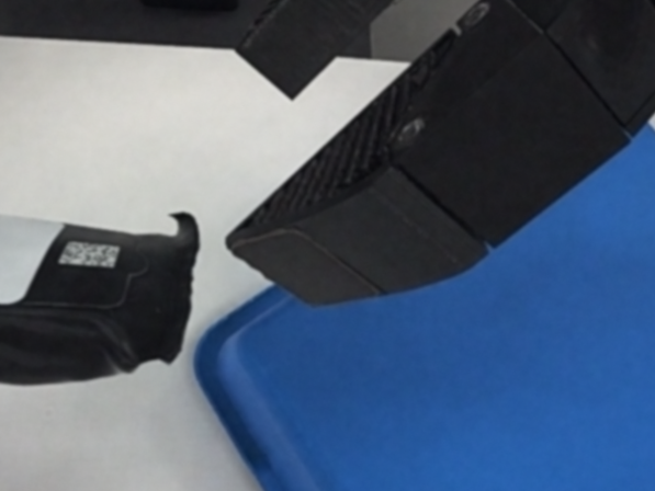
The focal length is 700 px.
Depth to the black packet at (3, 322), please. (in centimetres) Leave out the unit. 17.6
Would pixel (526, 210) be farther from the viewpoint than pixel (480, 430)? Nope
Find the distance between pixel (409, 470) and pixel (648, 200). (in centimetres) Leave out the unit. 20.0
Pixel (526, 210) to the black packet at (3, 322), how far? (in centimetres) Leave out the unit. 13.1
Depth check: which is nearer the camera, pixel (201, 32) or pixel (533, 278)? pixel (533, 278)
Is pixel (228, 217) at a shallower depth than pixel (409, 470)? Nope
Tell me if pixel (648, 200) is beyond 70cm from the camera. Nope
